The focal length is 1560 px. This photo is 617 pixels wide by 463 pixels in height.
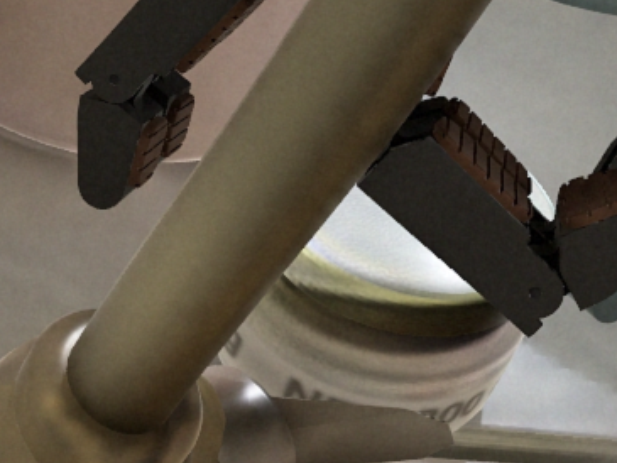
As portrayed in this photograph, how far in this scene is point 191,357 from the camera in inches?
11.06

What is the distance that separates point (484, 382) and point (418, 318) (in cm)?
3.8

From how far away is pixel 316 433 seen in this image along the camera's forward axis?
1.200 ft

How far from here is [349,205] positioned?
0.394 m

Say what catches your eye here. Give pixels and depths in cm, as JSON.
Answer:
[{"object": "tap lever", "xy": [300, 436], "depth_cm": 36.9}]

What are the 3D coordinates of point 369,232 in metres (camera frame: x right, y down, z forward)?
(0.015, 0.000, 0.388)

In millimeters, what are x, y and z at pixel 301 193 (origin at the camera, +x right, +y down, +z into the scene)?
(-1, -6, 248)

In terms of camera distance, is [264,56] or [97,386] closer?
[97,386]

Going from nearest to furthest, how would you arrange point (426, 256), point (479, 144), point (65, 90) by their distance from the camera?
point (479, 144), point (426, 256), point (65, 90)

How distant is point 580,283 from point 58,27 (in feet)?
0.631

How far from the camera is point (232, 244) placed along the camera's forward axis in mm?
258

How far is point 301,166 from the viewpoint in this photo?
24.3 cm

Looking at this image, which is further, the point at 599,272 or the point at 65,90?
the point at 65,90

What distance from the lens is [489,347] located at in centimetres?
39.7

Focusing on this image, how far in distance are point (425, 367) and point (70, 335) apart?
0.373 ft

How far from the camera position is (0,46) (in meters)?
0.444

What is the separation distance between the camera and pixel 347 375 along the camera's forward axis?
1.285 feet
